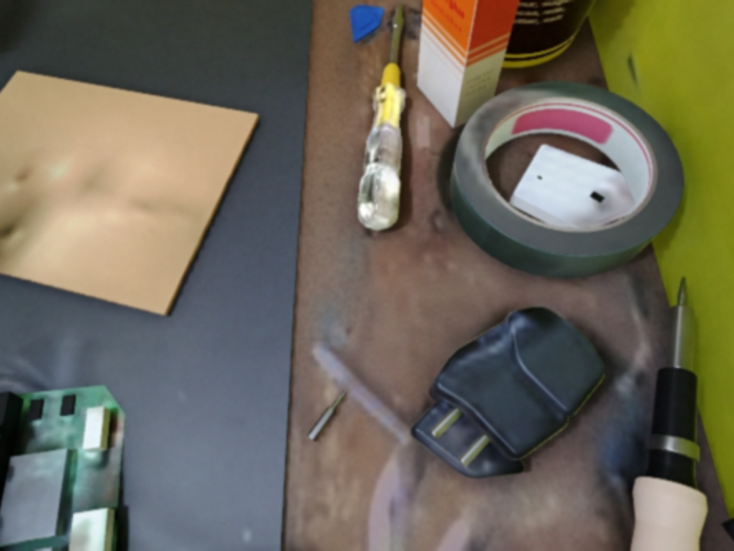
How far would I have to move to get from the soldering iron at pixel (669, 506) to the tape roll at pixel (649, 177) in a straight line? Use a full sentence.
The 3D distance between the soldering iron at pixel (669, 506) and the tape roll at pixel (649, 177) comes to 14.5 centimetres.
the depth at the soldering iron at pixel (669, 506)? Use a full sentence.
The soldering iron at pixel (669, 506) appears at a camera distance of 16.6 centimetres.
Taking the screwdriver at pixel (379, 149) as the reference, how far behind it is the blue pry pick at pixel (369, 19) in depth? Use a full sentence.
Compared with the screwdriver at pixel (379, 149), the blue pry pick at pixel (369, 19) is farther from the lens by 6.6 centimetres.
Which is nearer to us in this shot, the tan card at pixel (66, 177) or the black charger at pixel (529, 393)? Use a full sentence.
Of the black charger at pixel (529, 393) and the tan card at pixel (66, 177), the one nearer the lens is the black charger.
Report the point-to-point distance between the tan card at pixel (66, 177) and the black charger at pixel (529, 393). Use a full sentence.
The actual distance between the tan card at pixel (66, 177) and the black charger at pixel (529, 393) is close to 25.8 centimetres.
